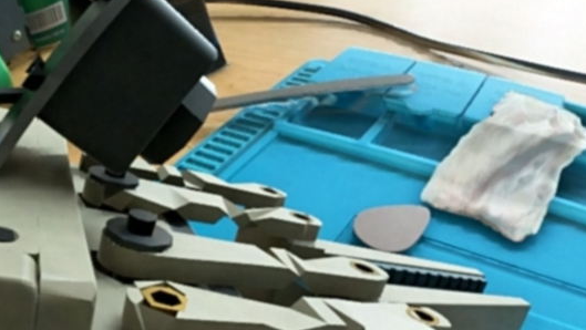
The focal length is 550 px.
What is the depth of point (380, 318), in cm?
8.4
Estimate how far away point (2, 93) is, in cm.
7.4
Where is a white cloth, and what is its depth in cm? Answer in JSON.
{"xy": [483, 166], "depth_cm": 22.7}
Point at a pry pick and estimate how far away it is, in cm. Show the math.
Location: (401, 230)
Opposite edges: (353, 228), (425, 228)
Apparent span = 425 − 353 = 72 px
Real span ≈ 2.7 cm
Distance = focal length × real span / apparent span = 550 × 2.7 / 72 = 20.6 cm
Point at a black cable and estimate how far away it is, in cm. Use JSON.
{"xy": [409, 35], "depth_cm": 35.1}
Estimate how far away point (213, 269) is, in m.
0.08
